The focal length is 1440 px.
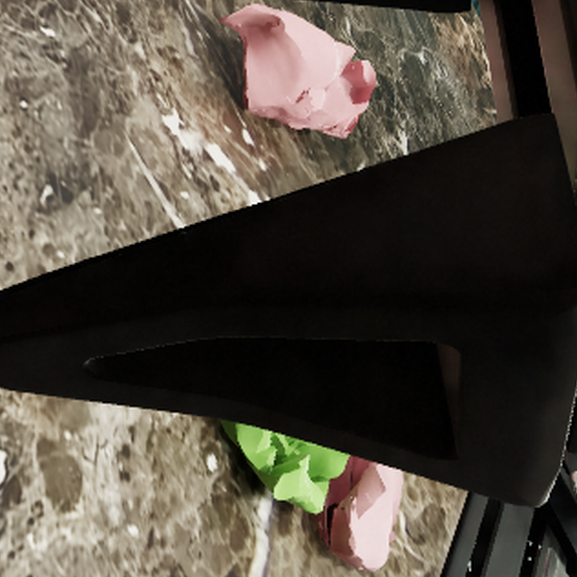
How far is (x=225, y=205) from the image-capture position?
1.484ft

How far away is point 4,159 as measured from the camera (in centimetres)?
35.3

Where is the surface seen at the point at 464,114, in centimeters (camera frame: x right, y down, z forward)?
(9.1, -8.9, 74.8)

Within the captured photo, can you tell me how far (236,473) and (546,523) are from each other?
24.8 cm

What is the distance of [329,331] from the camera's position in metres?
0.165

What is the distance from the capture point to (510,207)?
0.152m

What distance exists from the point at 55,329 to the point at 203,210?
10.40 inches

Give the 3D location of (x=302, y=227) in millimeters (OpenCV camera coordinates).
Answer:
(2, -7, 163)

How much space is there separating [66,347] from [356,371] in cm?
4.1

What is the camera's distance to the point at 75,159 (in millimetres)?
383

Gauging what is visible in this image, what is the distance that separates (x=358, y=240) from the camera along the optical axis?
0.159 m

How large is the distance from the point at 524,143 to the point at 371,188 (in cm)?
1.8

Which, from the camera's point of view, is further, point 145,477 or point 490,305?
point 145,477

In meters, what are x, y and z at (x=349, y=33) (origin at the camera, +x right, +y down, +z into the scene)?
(0.027, -0.109, 0.631)

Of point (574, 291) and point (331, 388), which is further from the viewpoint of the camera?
point (331, 388)

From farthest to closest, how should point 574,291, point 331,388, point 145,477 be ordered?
1. point 145,477
2. point 331,388
3. point 574,291

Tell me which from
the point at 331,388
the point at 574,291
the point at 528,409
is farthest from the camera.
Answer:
the point at 331,388

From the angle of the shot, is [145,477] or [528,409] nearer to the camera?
[528,409]

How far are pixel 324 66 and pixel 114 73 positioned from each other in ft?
0.307

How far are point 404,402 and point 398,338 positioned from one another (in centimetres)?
3.5

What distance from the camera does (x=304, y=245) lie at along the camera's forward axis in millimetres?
162

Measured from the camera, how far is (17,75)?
375 mm

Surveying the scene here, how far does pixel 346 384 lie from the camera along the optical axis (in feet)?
0.639
